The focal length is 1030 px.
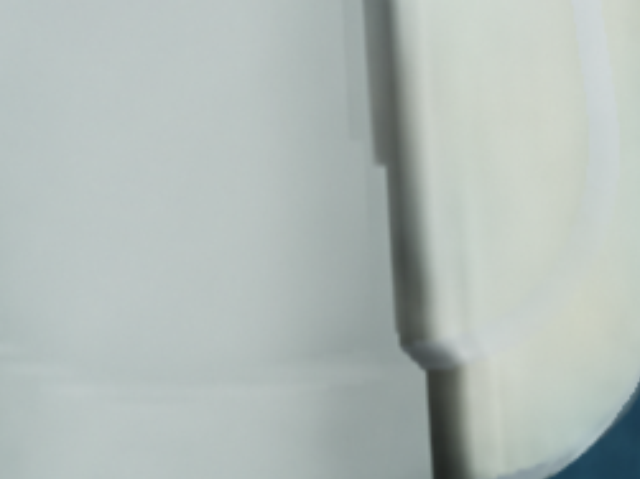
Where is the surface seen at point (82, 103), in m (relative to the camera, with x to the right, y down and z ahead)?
(-0.026, -0.015, 0.112)

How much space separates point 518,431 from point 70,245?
5.9cm

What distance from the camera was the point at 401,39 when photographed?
133 millimetres

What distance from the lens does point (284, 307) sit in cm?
12.0

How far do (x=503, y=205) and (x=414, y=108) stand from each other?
1.7 cm

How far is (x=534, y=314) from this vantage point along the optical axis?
13.4 centimetres

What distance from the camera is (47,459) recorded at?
101mm

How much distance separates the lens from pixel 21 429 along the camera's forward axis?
0.101 metres

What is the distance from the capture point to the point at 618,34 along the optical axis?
0.481 ft

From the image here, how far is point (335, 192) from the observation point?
0.125 meters

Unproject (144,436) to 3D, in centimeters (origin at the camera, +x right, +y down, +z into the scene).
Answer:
(-1.8, 2.1, 10.7)

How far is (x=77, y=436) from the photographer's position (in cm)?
10.3

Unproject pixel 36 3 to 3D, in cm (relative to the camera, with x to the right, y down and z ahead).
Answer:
(-3.1, -2.6, 11.1)

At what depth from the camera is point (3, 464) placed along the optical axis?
9.9 cm
